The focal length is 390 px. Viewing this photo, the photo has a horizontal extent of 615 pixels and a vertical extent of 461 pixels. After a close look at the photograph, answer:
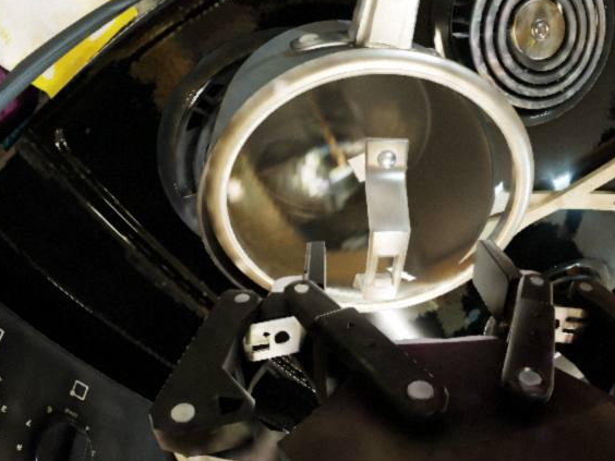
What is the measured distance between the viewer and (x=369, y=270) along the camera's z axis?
0.173 meters

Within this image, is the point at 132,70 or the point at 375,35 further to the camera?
the point at 132,70

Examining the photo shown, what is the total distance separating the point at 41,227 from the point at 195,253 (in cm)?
15.7

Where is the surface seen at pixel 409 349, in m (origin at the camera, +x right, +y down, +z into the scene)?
(0.026, 0.031, 0.095)

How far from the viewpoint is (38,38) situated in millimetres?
232

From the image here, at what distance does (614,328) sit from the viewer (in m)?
0.089

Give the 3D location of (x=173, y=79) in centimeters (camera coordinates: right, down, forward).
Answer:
(-10.3, -11.4, 26.8)

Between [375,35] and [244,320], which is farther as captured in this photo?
[375,35]

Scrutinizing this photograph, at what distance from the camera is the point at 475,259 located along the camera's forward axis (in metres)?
0.161

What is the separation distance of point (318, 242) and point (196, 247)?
0.813 ft

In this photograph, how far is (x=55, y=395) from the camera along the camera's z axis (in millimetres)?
207

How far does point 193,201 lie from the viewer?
1.138ft

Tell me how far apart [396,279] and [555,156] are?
27.8cm

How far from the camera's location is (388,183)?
0.550ft

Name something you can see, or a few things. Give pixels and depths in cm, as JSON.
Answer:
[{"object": "stove burner coil", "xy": [520, 28], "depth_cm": 23.9}]

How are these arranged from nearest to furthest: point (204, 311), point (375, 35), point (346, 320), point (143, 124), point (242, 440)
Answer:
1. point (242, 440)
2. point (346, 320)
3. point (375, 35)
4. point (143, 124)
5. point (204, 311)

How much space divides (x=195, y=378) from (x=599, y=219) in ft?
1.662

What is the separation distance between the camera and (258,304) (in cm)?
11.6
